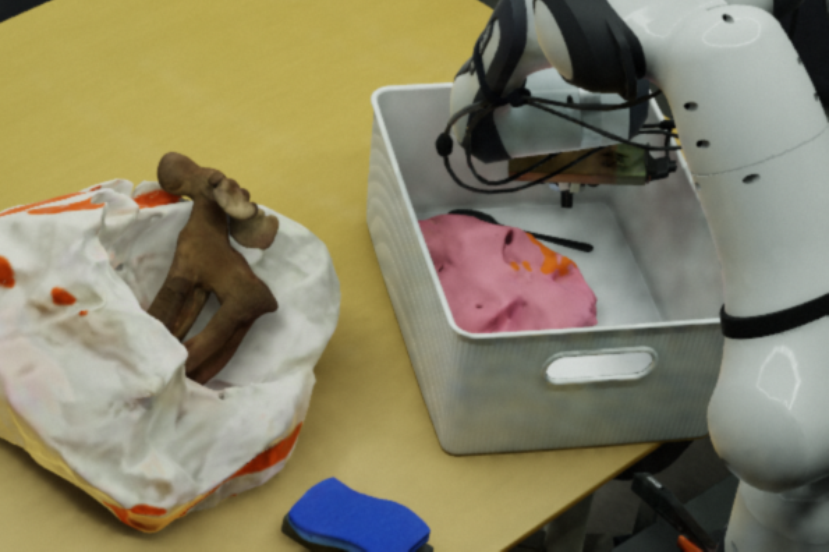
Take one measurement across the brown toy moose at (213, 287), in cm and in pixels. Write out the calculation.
Physical size ≈ 19.3 cm
Opposite edges: (206, 381), (222, 173)
Apparent size = √((222 − 206)² + (381 − 173)²) = 209 px
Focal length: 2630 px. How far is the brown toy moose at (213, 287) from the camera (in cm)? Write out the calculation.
Distance from the camera = focal length × physical size / apparent size = 2630 × 19.3 / 209 = 242.9 cm
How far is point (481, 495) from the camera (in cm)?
240.9
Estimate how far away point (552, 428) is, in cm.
244.0
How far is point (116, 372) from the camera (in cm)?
228.4
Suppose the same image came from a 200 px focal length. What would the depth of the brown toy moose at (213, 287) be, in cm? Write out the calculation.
Distance from the camera = focal length × physical size / apparent size = 200 × 19.3 / 209 = 18.5 cm
